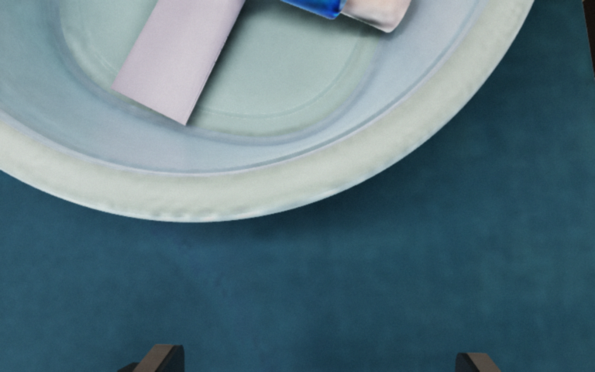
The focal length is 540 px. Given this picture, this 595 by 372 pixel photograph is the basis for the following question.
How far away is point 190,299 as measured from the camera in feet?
0.881

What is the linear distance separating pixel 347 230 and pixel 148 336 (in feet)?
0.364

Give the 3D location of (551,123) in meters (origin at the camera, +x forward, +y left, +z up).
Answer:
(0.274, -0.128, 0.031)

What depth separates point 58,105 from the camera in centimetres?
22.9

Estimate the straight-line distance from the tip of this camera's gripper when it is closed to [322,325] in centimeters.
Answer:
12.4

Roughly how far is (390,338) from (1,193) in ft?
0.679

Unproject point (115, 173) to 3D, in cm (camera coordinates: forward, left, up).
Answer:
(17.9, 6.0, 0.4)

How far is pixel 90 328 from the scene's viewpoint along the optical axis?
0.878ft

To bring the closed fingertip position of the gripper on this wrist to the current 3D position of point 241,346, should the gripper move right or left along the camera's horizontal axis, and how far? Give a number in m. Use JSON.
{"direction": "left", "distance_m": 0.033}

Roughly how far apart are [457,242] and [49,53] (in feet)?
0.723

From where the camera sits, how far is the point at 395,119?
18.0cm

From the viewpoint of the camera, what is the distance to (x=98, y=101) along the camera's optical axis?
0.265 metres

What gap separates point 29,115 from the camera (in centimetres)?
19.8

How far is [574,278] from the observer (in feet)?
0.879

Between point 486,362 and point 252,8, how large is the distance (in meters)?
0.207

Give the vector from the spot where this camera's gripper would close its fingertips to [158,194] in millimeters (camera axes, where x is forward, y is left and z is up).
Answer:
(34, 51, 49)

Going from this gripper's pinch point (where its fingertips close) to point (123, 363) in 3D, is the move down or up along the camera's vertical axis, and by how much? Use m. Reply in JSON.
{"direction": "down", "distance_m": 0.035}

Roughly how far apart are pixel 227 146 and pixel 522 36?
0.527 ft

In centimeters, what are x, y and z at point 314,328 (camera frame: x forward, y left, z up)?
(26.7, -0.8, -7.0)

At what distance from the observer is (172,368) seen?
13.3cm

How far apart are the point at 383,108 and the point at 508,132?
0.370 feet

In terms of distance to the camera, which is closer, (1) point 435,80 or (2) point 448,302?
(1) point 435,80

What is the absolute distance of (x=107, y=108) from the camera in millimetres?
263

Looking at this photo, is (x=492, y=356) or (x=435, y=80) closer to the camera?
(x=435, y=80)

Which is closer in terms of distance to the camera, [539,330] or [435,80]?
[435,80]
